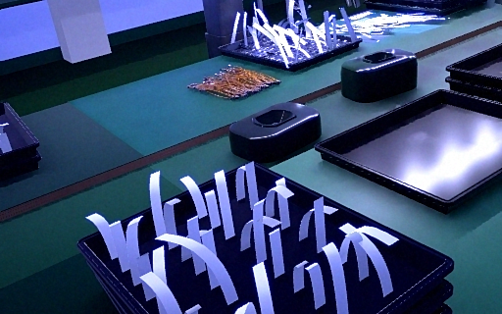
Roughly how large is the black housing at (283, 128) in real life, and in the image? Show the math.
True size ≈ 22.6 cm
Edge pixels: (232, 152), (319, 113)
Size in the image = √((319 − 232)² + (152 − 113)²) = 95 px
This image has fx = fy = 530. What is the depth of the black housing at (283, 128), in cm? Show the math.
Depth = focal length × true size / size in the image = 530 × 22.6 / 95 = 126.1 cm
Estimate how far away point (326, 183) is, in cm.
103.5
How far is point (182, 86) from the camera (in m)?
1.679
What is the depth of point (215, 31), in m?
2.454
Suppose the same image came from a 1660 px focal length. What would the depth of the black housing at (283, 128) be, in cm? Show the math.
Depth = focal length × true size / size in the image = 1660 × 22.6 / 95 = 394.9 cm
